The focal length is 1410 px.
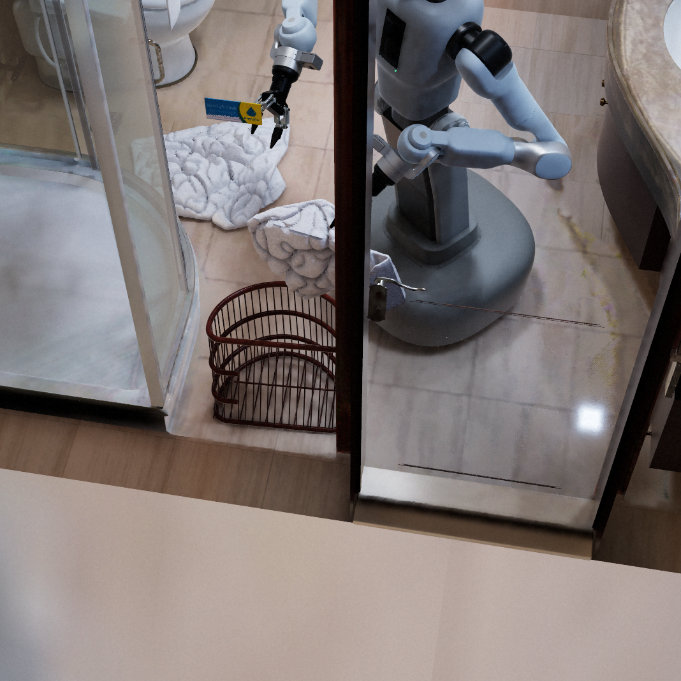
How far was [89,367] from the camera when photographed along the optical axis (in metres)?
4.272

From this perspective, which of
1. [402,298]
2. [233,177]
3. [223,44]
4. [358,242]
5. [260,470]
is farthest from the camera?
[223,44]

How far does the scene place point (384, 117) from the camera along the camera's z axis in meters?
3.835

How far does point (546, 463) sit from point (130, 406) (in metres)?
1.233

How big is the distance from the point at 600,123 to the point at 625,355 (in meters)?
0.962

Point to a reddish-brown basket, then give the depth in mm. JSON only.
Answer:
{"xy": [314, 347], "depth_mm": 3904}

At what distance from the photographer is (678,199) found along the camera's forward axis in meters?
3.741

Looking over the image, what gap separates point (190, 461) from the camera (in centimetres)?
417.7

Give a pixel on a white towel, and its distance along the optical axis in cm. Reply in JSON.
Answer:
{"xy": [287, 231], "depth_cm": 364.8}

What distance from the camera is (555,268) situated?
4.567 m

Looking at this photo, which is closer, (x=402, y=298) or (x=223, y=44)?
(x=402, y=298)

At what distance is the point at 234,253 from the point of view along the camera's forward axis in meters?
4.607

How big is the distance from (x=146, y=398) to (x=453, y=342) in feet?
3.112

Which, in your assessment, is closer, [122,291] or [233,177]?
[122,291]

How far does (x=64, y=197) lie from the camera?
4.639 m

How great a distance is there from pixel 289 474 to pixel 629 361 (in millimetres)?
1111

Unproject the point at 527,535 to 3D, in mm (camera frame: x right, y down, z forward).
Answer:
(532, 555, 4026)

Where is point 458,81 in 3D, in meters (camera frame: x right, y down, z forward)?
(0.306, -0.670, 3.658)

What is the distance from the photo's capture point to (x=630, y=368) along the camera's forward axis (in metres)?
4.353
